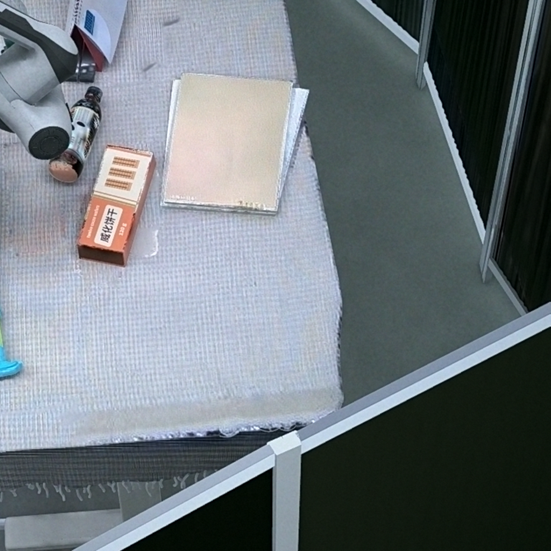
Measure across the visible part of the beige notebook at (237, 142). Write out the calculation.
True size ≈ 20.6 cm
Opposite edges: (172, 135), (284, 148)
Size in pixels = √((284 - 172)² + (148 - 135)²) = 113 px
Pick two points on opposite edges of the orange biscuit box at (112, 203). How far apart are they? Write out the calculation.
True size ≈ 9.5 cm
Opposite edges: (90, 197), (141, 212)
Size in pixels = √((141 - 90)² + (212 - 197)²) = 53 px
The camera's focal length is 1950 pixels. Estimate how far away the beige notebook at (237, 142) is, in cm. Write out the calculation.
Distance from the camera = focal length · true size / size in pixels = 1950 · 20.6 / 113 = 355.5 cm
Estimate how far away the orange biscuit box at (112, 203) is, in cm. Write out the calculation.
Distance from the camera = focal length · true size / size in pixels = 1950 · 9.5 / 53 = 349.5 cm
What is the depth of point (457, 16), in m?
4.11
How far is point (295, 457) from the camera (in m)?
2.09
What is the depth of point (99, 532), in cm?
391.7
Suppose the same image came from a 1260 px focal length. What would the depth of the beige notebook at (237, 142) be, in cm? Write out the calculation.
Distance from the camera = focal length · true size / size in pixels = 1260 · 20.6 / 113 = 229.7 cm
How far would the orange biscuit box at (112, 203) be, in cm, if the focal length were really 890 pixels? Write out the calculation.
Distance from the camera = focal length · true size / size in pixels = 890 · 9.5 / 53 = 159.5 cm
